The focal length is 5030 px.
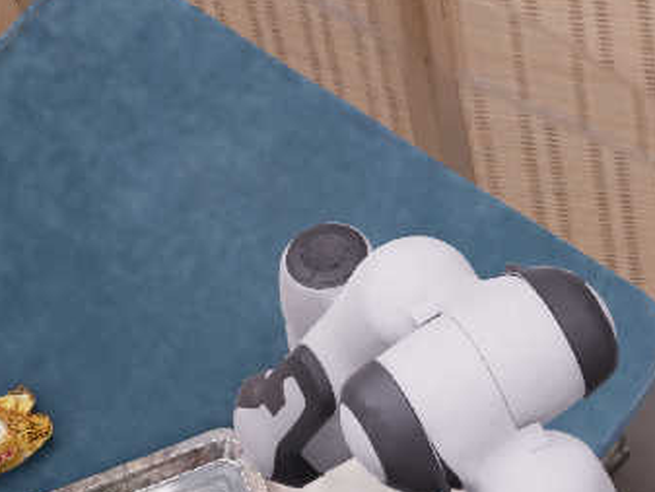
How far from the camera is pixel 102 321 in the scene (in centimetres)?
453.8

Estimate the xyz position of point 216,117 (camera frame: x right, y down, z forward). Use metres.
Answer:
(-0.102, -0.118, 4.628)

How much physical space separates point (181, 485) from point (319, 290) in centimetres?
39.5

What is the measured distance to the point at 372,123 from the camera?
461.2cm

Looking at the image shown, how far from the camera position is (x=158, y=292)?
4.55m

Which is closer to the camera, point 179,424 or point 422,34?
point 179,424

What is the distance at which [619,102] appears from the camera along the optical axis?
4.88m

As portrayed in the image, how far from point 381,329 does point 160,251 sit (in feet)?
2.56

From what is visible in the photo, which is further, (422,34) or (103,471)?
(422,34)

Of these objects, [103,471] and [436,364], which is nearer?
[436,364]

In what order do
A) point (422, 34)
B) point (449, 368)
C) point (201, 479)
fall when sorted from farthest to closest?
point (422, 34) → point (201, 479) → point (449, 368)

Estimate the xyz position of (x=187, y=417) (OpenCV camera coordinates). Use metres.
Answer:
(-0.125, 0.153, 4.487)

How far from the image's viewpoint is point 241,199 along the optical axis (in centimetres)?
458.6

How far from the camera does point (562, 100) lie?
4.91 meters

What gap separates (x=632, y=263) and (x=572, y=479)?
1463 mm

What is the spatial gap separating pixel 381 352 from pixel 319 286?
291mm

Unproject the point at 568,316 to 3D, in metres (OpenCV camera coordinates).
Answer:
(0.179, 0.052, 3.740)

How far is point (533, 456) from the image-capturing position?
12.271 ft

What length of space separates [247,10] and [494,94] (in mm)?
276

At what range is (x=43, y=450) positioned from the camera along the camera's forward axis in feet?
14.71

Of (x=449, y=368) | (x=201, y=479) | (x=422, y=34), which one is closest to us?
(x=449, y=368)

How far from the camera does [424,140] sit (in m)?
5.07

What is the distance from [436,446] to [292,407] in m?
0.30
